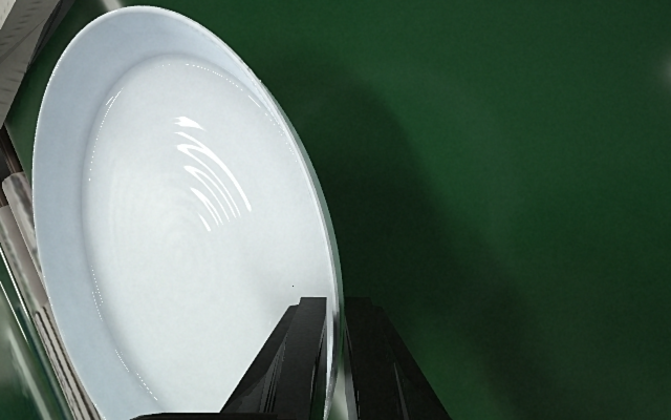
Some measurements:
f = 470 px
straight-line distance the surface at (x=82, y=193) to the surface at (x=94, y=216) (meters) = 0.013
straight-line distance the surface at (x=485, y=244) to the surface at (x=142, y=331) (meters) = 0.156
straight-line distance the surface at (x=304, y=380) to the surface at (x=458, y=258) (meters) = 0.116
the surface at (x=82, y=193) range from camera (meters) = 0.226
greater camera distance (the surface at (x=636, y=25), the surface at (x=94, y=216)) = surface at (x=94, y=216)
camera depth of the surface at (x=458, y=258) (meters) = 0.191
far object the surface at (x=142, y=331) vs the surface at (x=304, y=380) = surface at (x=142, y=331)
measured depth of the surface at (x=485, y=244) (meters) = 0.184
